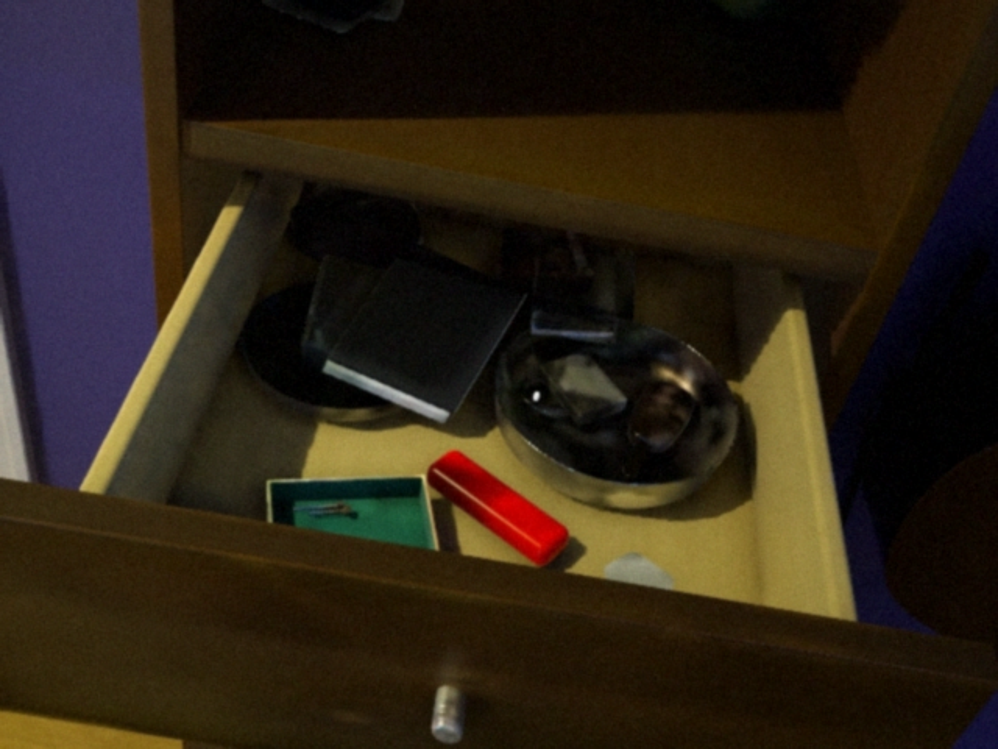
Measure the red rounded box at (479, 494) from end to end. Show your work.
Real span ≈ 7.3 cm
Edges: (435, 462), (559, 552)
Span in the image = sqrt((559 - 435)^2 + (552 - 462)^2) = 153 px
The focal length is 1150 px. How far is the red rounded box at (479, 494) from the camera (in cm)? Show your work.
Distance from the camera = focal length * real span / span in the image = 1150 * 7.3 / 153 = 54.9 cm
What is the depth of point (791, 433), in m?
0.532
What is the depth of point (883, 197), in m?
0.550
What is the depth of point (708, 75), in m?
0.654
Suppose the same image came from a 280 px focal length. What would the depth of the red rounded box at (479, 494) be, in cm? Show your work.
Distance from the camera = focal length * real span / span in the image = 280 * 7.3 / 153 = 13.4 cm
